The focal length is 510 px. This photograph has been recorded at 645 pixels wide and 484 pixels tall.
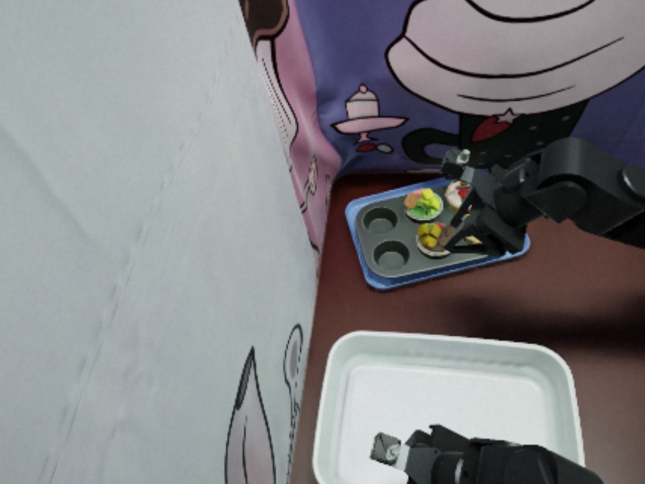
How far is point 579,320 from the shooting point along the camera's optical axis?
850 mm

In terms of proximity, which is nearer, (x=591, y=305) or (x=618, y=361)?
(x=618, y=361)

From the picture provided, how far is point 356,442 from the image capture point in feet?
2.556

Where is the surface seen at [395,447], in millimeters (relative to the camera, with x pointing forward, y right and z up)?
(513, 74, -206)

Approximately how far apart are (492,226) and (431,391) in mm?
332

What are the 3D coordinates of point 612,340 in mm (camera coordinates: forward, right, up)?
(823, 463, -156)

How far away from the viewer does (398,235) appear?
37.91 inches

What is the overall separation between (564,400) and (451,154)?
0.399 m

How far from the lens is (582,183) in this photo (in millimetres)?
532

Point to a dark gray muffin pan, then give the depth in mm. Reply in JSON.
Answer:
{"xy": [380, 234], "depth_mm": 971}

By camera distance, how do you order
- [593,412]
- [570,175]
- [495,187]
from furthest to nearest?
[593,412] → [495,187] → [570,175]

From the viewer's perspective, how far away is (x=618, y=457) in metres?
0.723

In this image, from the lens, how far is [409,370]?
0.835m

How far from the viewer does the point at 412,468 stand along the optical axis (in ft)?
1.768

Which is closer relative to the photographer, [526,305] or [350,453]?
[350,453]

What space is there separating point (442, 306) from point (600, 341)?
0.821 ft

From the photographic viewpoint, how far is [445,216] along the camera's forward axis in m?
0.975

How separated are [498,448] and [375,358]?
14.33 inches
